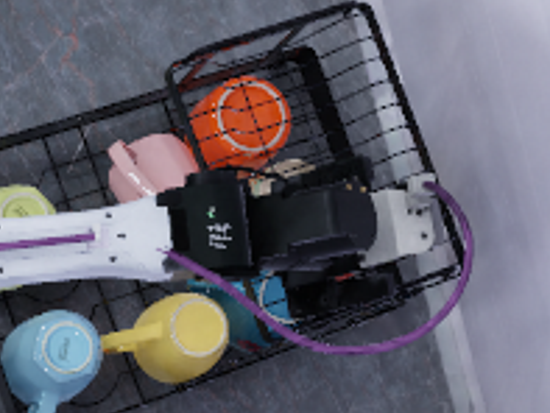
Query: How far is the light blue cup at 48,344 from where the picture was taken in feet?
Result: 6.3
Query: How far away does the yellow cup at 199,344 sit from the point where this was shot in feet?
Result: 6.4
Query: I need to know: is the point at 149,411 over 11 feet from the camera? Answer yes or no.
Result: no
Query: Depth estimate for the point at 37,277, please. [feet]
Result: 5.4
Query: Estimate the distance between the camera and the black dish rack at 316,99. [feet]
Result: 7.0
